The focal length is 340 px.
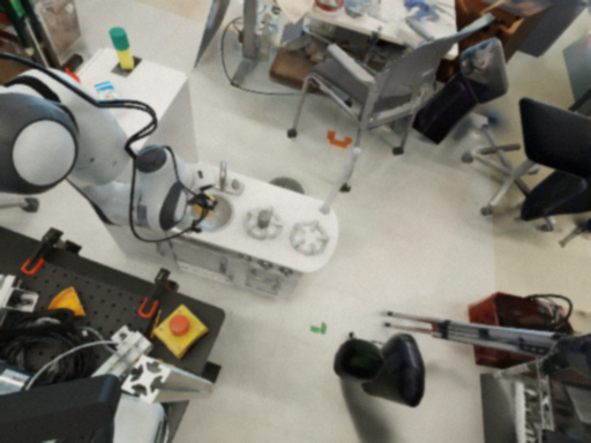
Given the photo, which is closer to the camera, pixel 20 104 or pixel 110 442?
pixel 20 104

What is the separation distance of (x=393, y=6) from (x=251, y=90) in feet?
3.035

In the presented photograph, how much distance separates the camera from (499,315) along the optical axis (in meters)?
1.462

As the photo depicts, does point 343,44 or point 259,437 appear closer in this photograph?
point 259,437

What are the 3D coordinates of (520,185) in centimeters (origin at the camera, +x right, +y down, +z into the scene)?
(130.2, -21.1, 196.5)

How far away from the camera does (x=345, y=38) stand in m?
2.252

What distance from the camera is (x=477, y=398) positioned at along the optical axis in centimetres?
148.2

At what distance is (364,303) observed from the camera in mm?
1599

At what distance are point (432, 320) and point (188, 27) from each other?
93.17 inches

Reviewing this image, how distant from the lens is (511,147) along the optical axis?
2.099 meters

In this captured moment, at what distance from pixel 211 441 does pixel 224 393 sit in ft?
0.519

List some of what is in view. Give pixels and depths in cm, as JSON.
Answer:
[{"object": "toy kitchen panel", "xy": [241, 275], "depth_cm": 135.5}, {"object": "orange wedge-shaped tray", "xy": [64, 300], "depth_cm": 71.5}, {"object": "black orange clamp", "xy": [150, 303], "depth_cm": 73.5}, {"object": "green block", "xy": [118, 32], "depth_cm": 84.8}, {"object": "emergency stop button box", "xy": [177, 328], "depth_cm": 64.8}]

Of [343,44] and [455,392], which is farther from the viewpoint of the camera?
[343,44]

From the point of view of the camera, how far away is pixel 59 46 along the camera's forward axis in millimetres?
1982

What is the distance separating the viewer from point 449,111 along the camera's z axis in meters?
2.171

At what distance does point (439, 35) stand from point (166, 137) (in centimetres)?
154.5

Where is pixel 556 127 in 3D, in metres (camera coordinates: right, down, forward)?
(1.290, -0.464, 1.672)

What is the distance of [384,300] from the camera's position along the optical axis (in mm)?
1625
